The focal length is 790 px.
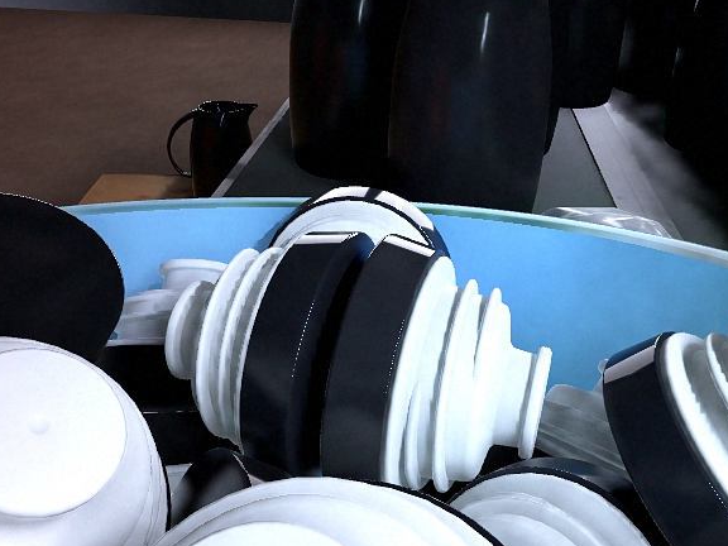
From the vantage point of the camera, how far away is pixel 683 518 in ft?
0.56

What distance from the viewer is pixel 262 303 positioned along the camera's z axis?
205 mm

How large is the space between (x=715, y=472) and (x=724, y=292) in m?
0.10

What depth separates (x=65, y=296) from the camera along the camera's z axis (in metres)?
0.25

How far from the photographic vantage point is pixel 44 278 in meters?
0.25

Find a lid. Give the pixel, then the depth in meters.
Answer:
[411, 326], 0.196 meters

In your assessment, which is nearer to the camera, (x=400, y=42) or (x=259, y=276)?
(x=259, y=276)

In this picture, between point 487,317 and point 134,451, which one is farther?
point 487,317

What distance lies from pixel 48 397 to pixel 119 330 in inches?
5.88

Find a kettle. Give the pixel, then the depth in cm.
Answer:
(228,121), 138.8 cm

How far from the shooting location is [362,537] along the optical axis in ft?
0.34

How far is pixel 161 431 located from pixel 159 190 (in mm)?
1404

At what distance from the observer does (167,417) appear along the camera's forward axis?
224 mm

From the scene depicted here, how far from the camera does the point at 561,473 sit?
0.19m

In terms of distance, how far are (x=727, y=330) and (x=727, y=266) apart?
0.02 meters

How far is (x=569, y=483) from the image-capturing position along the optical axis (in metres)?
0.19

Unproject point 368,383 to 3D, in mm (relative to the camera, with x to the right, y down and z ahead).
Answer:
(1, 27, 192)

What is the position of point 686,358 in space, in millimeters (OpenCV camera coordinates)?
(81, 21, 198)

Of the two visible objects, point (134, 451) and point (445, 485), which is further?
point (445, 485)
